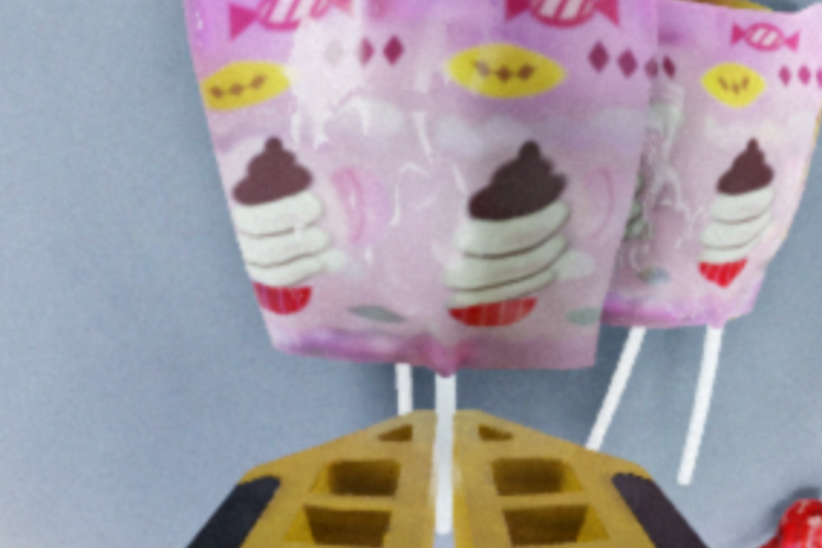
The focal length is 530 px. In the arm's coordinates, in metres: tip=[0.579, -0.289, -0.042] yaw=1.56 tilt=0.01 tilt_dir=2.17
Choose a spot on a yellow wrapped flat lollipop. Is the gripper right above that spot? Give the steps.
Yellow wrapped flat lollipop: pixel (633, 344)
Going straight down, the gripper lands at: (443, 353)
Error right in the picture ≈ 0.040 m
Error up in the picture ≈ 0.006 m
Picture right, in the arm's axes = (cos(yaw), sin(yaw)) = (cos(1.56), sin(1.56)) = (0.011, 1.000)
Picture up, in the arm's axes = (-sin(yaw), cos(yaw)) = (-1.000, 0.011)
Move = error right · picture right + error up · picture up = 0.040 · (0.011, 1.000) + 0.006 · (-1.000, 0.011) = (-0.006, 0.040) m
Goal = tip + move = (0.579, -0.289) + (-0.006, 0.040) = (0.573, -0.249) m
Length of the move = √((-0.006)² + 0.040²) = 0.040 m
Lined up (within 0.02 m)? 0.040 ≥ 0.02, so no
